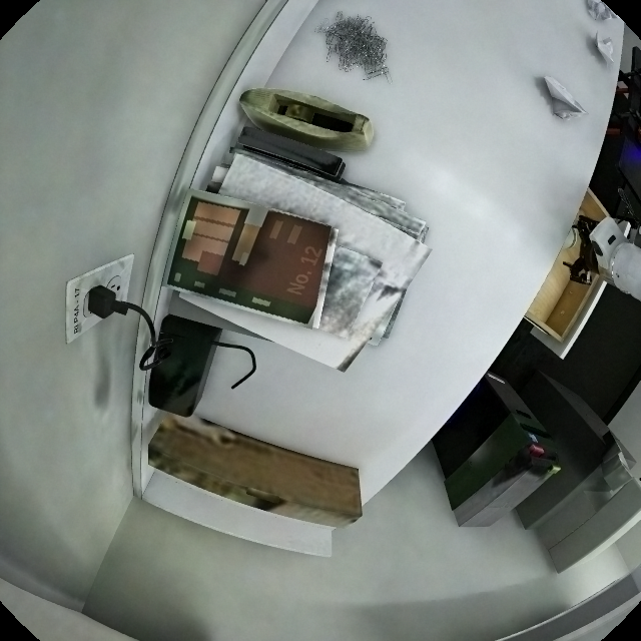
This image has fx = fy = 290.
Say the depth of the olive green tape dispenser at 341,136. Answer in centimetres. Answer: 32.9 centimetres
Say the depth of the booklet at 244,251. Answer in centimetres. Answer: 34.0 centimetres
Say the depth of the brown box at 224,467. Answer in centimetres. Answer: 50.9 centimetres
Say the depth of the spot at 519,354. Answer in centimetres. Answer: 148.8 centimetres
